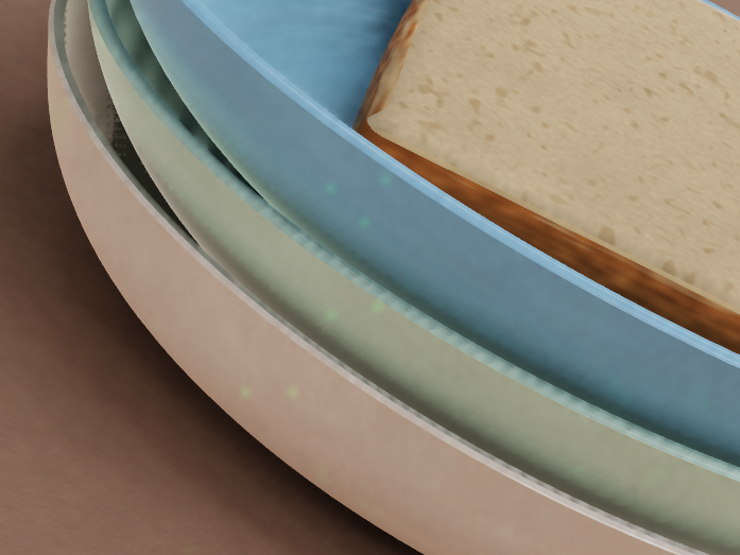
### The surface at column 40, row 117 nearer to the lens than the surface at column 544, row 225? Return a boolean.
False

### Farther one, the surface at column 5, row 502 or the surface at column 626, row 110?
The surface at column 626, row 110.

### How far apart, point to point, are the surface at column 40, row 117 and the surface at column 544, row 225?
108mm.

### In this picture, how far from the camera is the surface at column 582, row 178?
415mm.

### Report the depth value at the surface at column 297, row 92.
362mm.

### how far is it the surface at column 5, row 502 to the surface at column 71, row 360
44mm.

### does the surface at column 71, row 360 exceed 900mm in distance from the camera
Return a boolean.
False

